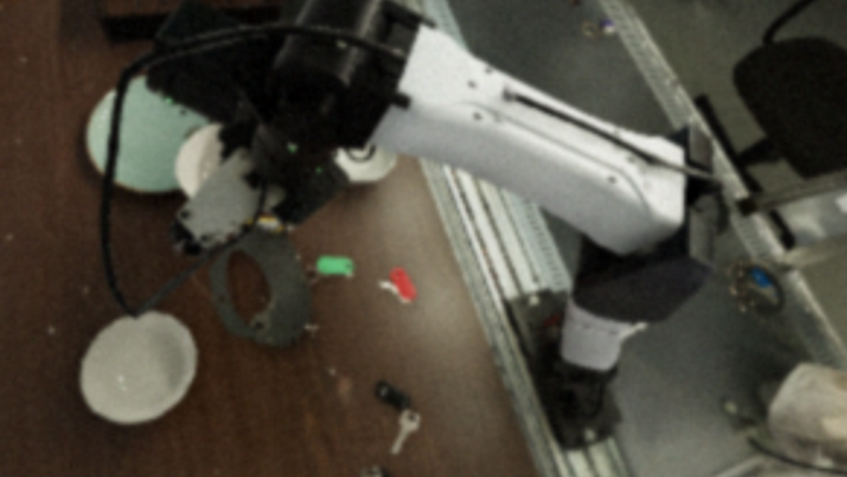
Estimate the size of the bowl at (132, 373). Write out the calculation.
True size ≈ 11.5 cm
Opposite edges: (101, 331), (174, 404)
Size in the image = sqrt((174 - 101)^2 + (404 - 331)^2) = 103 px
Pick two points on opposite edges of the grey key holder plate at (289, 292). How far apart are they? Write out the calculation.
True size ≈ 12.1 cm
Opposite edges: (212, 296), (305, 275)
Size in the image = sqrt((305 - 212)^2 + (296 - 275)^2) = 95 px
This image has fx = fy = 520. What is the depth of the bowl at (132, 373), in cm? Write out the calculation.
Distance from the camera = focal length * true size / size in the image = 520 * 11.5 / 103 = 58.1 cm
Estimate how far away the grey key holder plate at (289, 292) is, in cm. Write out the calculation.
Distance from the camera = focal length * true size / size in the image = 520 * 12.1 / 95 = 66.2 cm
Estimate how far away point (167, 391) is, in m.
0.598
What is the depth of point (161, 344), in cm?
62.1
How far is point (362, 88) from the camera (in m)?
0.259
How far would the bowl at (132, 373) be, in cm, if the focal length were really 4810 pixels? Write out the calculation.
Distance from the camera = focal length * true size / size in the image = 4810 * 11.5 / 103 = 537.0 cm
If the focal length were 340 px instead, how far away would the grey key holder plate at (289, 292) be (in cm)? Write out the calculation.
Distance from the camera = focal length * true size / size in the image = 340 * 12.1 / 95 = 43.3 cm
